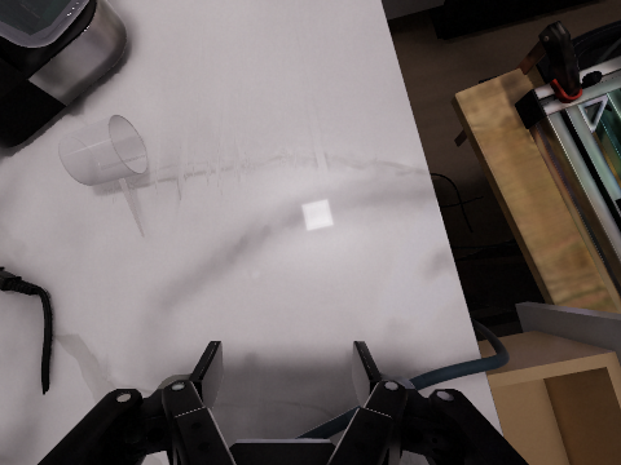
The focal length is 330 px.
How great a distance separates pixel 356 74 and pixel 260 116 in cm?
9.0

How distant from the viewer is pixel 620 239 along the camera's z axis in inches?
16.25

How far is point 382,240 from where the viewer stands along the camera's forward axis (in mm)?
265

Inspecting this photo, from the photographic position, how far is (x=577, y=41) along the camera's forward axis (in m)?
0.471

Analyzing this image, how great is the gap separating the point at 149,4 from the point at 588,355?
1.763 ft

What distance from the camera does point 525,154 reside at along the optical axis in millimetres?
470

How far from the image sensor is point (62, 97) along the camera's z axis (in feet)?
0.898

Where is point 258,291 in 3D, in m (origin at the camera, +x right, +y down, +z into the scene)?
(-0.044, 0.047, 0.263)

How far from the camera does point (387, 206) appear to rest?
0.880 feet

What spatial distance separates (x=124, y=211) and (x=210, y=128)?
0.103 m

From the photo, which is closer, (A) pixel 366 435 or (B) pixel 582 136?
(A) pixel 366 435

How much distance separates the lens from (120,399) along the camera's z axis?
0.111m

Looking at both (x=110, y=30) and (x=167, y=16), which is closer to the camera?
(x=110, y=30)

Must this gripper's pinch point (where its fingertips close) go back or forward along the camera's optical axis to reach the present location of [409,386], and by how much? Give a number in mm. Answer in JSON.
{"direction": "back", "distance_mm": 41}

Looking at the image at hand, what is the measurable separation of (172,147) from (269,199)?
0.324 feet

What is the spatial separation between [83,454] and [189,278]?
18.0cm

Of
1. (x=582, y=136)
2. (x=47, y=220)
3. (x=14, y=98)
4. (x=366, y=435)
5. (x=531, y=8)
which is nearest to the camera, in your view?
(x=366, y=435)

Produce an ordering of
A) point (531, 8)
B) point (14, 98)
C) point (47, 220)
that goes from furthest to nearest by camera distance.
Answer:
point (531, 8) → point (47, 220) → point (14, 98)

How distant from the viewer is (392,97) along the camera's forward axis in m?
0.280

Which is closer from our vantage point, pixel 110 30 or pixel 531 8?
pixel 110 30

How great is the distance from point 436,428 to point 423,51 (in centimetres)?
142.3

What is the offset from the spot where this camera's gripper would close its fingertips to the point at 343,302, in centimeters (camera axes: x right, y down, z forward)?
(3.8, -0.9, 8.2)

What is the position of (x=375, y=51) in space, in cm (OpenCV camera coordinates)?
(5.5, -15.6, 28.6)

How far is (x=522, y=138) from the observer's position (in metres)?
0.472

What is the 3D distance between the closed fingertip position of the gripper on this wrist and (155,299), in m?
0.145

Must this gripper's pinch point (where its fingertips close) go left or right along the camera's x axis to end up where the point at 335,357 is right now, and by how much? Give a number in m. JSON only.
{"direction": "right", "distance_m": 0.032}

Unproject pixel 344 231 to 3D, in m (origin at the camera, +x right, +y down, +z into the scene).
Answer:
(0.026, -0.001, 0.267)
